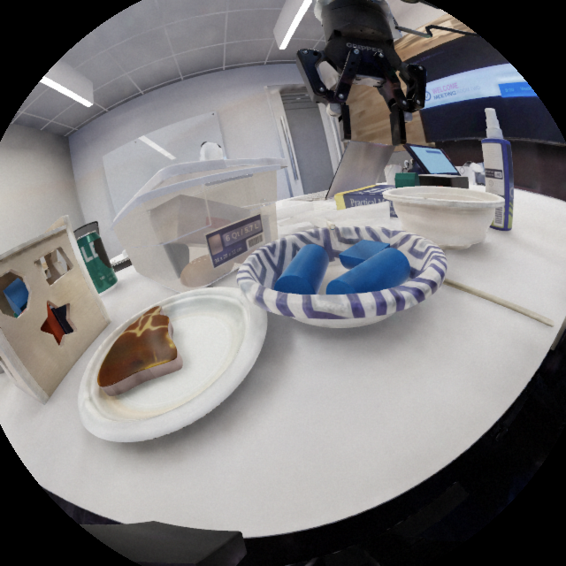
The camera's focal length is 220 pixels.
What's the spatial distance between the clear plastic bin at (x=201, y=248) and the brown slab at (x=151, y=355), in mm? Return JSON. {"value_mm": 127}
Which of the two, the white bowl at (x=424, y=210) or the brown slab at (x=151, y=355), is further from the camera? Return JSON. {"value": "white bowl"}
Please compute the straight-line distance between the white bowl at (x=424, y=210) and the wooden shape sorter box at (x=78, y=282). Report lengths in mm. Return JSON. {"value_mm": 366}
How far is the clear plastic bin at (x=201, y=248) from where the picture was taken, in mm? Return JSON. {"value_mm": 214}
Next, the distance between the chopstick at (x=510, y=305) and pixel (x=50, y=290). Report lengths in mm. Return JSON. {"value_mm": 383}
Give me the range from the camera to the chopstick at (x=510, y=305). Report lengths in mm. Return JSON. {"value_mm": 90}
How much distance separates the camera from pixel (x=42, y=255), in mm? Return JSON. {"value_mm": 116}
